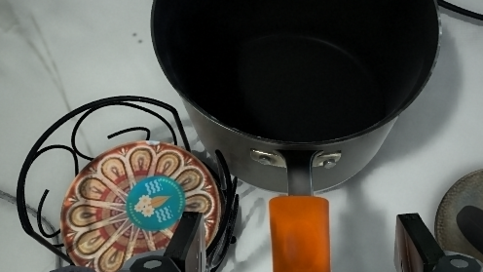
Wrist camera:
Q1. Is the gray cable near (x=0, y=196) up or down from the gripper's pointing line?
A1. down

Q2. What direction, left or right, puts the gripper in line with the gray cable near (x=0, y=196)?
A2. left

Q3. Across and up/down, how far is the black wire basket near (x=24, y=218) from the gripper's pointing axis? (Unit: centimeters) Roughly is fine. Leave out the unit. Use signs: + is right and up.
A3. [-15, -3]

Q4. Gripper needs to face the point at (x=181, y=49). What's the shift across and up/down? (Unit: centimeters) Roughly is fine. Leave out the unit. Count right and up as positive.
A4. [-8, 5]

